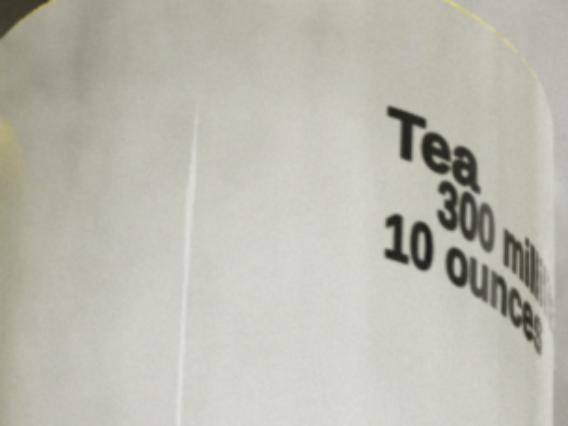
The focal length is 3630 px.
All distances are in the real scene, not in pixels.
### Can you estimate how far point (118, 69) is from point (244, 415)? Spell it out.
Six centimetres.

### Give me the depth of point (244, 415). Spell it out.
Forty-four centimetres.

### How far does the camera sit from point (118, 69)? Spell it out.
Forty-seven centimetres.

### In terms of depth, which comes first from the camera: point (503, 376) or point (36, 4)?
Point (503, 376).

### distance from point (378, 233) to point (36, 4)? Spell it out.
Eleven centimetres.

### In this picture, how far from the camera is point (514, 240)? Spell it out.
Forty-seven centimetres.

